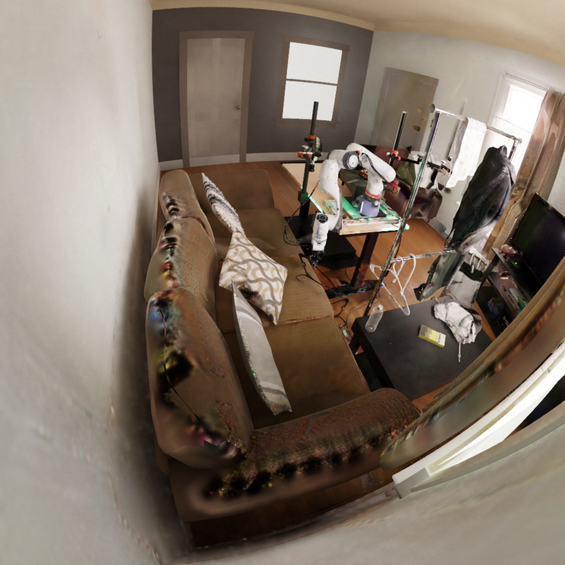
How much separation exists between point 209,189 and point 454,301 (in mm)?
1845

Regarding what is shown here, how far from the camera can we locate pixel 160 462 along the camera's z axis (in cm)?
79.2

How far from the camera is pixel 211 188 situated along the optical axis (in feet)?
6.029

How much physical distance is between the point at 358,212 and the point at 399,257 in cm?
61.2

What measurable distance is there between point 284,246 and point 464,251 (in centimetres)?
122.0

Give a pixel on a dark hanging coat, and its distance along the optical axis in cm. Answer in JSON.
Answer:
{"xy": [480, 198], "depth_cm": 121.9}

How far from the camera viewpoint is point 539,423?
0.350 metres

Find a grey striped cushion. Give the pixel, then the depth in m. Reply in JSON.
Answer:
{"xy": [254, 344], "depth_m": 1.188}

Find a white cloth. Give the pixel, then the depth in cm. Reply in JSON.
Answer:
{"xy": [469, 133], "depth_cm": 93.5}

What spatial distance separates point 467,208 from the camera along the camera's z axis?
1433 mm

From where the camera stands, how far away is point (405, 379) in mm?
1355

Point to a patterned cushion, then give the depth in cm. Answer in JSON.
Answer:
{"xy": [247, 259], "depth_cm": 154.0}

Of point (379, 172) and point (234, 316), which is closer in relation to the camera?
point (234, 316)

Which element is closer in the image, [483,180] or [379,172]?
[483,180]

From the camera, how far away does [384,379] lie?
140.5 cm

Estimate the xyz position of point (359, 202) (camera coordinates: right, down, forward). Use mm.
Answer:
(530, -549, 1892)

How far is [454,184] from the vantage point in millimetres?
1117

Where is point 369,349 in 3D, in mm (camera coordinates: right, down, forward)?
(483, 372, 1529)

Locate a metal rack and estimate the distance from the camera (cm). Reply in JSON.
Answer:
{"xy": [426, 154], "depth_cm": 98.5}

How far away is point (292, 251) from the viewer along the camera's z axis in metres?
2.057

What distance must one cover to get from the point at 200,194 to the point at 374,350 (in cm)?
179.5

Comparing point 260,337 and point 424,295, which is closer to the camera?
point 260,337

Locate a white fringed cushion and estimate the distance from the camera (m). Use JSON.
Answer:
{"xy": [213, 199], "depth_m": 1.749}
